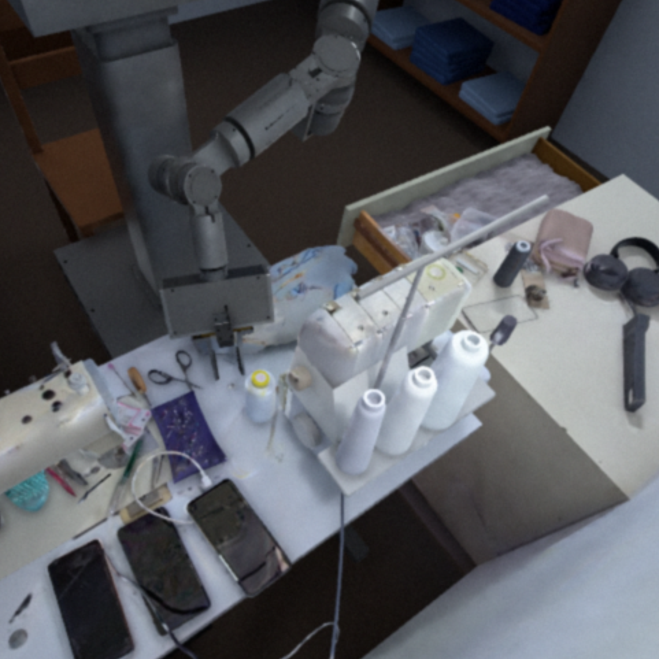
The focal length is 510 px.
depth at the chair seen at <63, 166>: 160 cm
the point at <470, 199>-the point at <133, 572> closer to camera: The point at <133, 572>
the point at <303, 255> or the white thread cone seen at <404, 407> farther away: The point at <303, 255>
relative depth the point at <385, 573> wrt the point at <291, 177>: -97 cm
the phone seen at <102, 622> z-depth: 64 cm
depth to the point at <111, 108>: 95 cm
